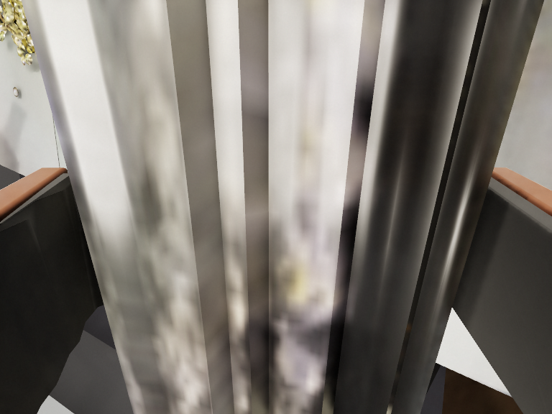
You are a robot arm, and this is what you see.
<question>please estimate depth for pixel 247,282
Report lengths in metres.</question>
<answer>Depth: 0.052 m.</answer>
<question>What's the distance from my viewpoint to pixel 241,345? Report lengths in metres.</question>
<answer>0.059 m or so.</answer>
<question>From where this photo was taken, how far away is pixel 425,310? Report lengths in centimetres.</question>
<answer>Looks like 6.4 cm.</answer>
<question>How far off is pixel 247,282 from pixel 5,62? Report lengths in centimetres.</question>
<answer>Roughly 57.7 cm.</answer>
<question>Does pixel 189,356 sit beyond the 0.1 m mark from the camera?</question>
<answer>No</answer>
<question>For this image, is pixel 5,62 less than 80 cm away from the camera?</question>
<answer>Yes</answer>
